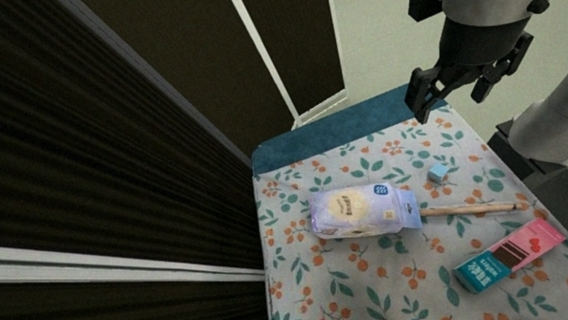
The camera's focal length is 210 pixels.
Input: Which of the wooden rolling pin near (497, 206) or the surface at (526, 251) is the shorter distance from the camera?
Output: the surface at (526, 251)
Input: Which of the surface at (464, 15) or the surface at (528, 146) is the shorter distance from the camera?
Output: the surface at (464, 15)
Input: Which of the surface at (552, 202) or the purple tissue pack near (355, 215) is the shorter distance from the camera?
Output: the purple tissue pack near (355, 215)
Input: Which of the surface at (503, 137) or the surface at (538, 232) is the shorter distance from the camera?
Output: the surface at (538, 232)
